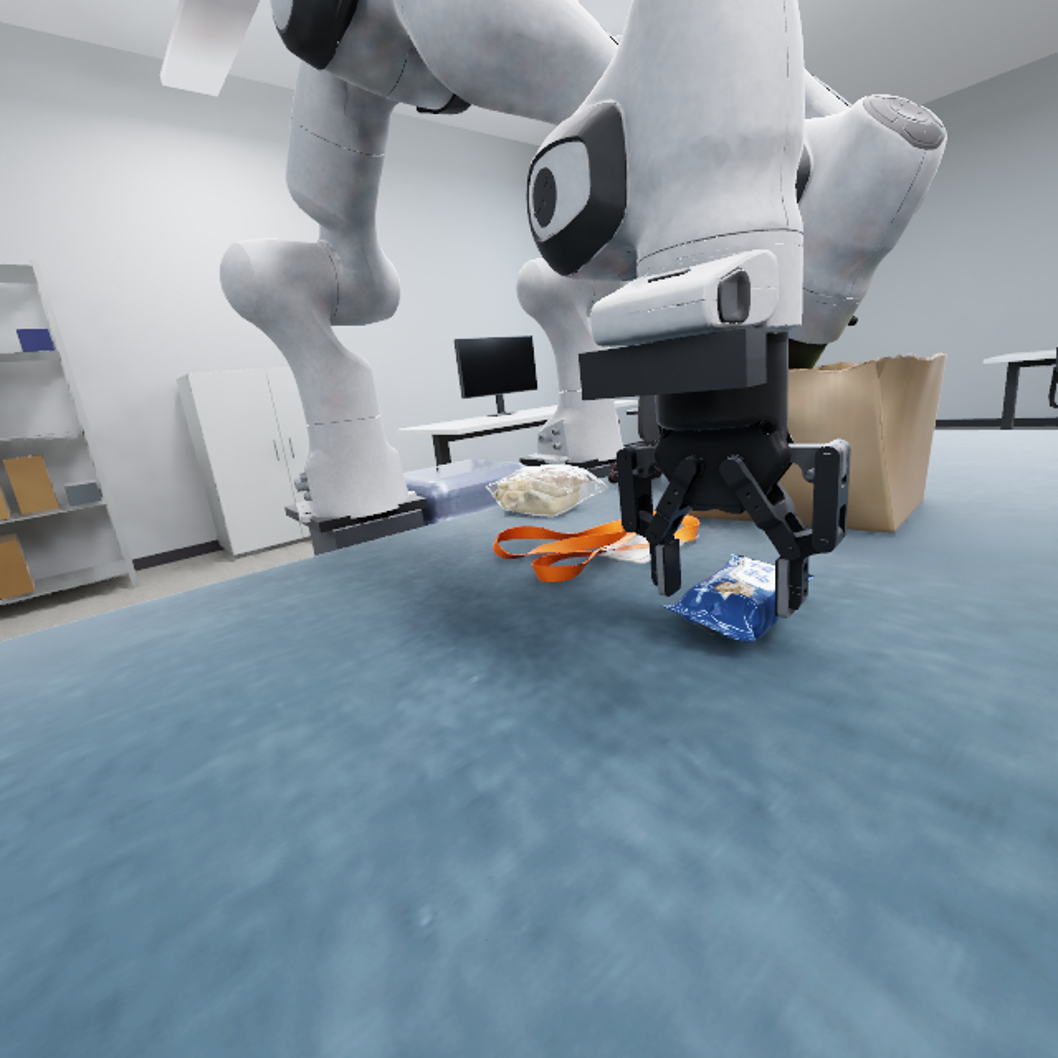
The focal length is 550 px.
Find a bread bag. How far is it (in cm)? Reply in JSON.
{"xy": [569, 490], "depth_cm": 68.3}
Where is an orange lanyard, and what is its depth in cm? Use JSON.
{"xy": [597, 539], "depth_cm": 56.7}
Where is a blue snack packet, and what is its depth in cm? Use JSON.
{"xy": [731, 587], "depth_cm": 35.3}
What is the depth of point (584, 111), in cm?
31.6
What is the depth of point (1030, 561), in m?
0.420
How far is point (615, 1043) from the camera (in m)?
0.147
